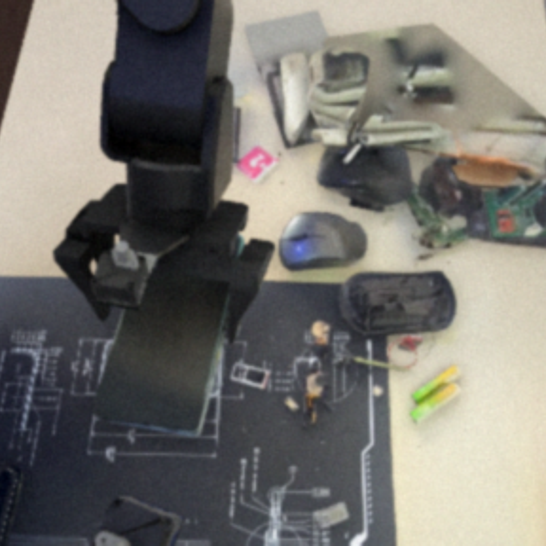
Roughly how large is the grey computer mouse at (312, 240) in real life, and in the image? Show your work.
Actual span ≈ 7.6 cm
Edge pixels: (278, 243), (367, 236)
Span in the image = √((367 − 278)² + (243 − 236)²) = 89 px
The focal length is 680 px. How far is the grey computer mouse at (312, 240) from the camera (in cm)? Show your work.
Depth = focal length × actual span ÷ span in the image = 680 × 7.6 ÷ 89 = 58.1 cm
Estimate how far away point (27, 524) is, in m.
0.49
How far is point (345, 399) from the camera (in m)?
0.53
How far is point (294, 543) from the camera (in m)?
0.48
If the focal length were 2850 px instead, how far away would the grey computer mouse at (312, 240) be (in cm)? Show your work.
Depth = focal length × actual span ÷ span in the image = 2850 × 7.6 ÷ 89 = 243.4 cm
